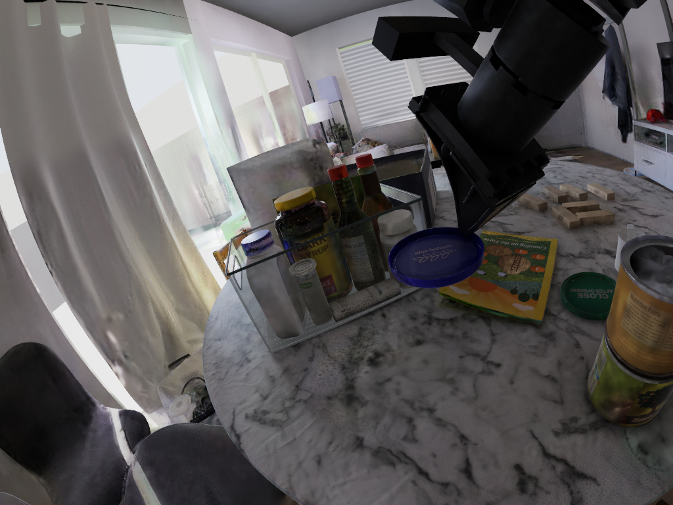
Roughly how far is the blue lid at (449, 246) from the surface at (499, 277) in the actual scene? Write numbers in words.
one hundred forty-four millimetres

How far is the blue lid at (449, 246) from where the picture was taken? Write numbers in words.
two hundred sixty-two millimetres

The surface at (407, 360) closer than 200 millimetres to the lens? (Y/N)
N

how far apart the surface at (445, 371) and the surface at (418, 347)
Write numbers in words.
forty-seven millimetres

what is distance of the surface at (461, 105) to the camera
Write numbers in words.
one hundred seventy-seven millimetres

